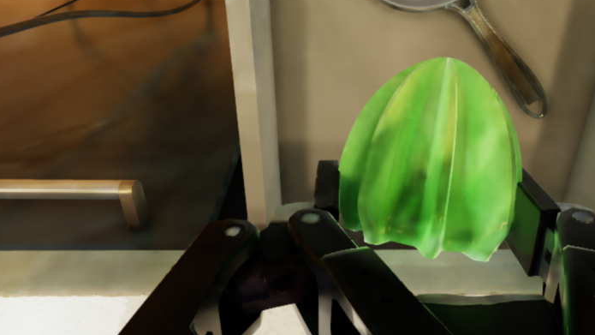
### Before I do anything, I need to know how wide the green lemon reamer is. (in inches)
2.1 inches

### What depth would a depth sensor at the camera report for the green lemon reamer? (in inches)
4.9 inches

